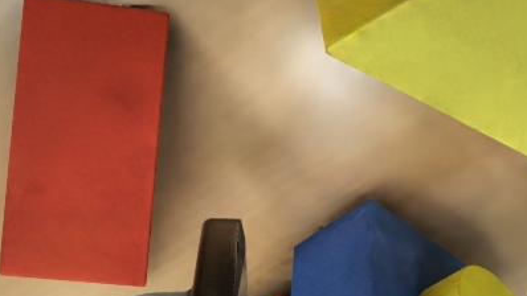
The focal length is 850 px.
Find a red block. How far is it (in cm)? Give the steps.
Pixel: (61, 87)
Edges: (72, 281), (97, 2)
Size in pixels = √((97 - 72)² + (281 - 2)²) = 280 px
True size ≈ 7.2 cm
Distance from the camera = focal length · true size / size in pixels = 850 · 7.2 / 280 = 21.9 cm
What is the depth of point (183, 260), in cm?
29.1
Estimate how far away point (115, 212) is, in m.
0.22
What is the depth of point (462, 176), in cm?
27.4
